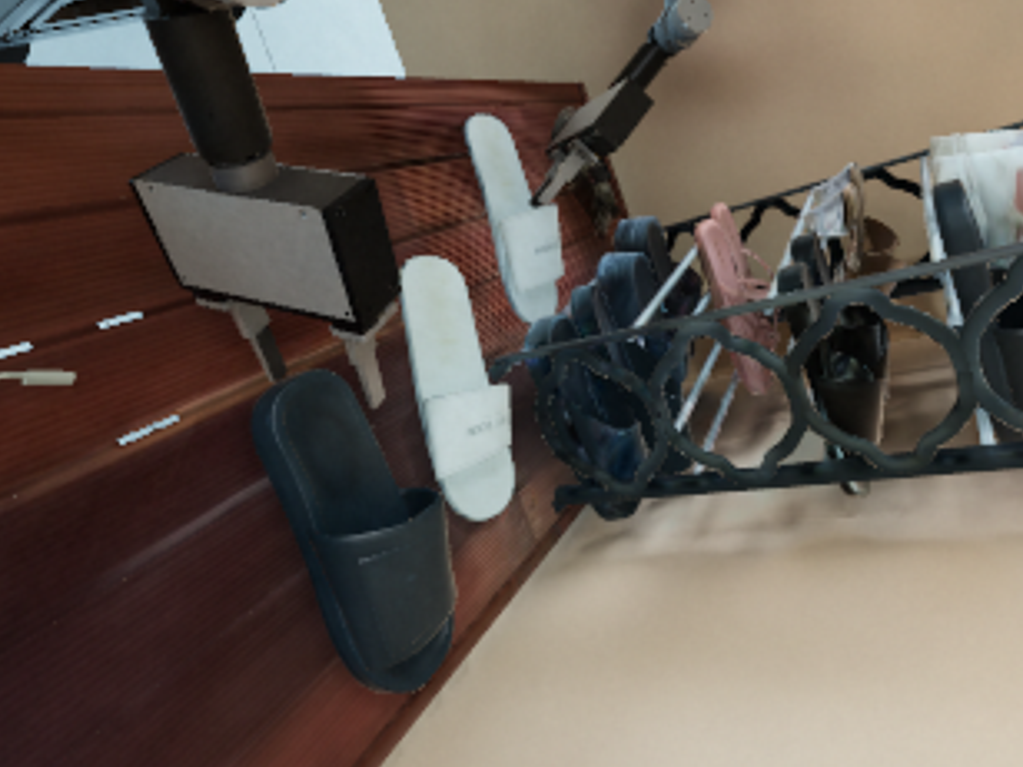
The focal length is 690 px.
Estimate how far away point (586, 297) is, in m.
0.841
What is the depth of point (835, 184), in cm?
91.3
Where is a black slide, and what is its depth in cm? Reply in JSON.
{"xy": [317, 463], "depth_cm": 52.6}
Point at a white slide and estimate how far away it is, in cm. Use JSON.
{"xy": [493, 154], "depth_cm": 88.9}
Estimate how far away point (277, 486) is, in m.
0.511
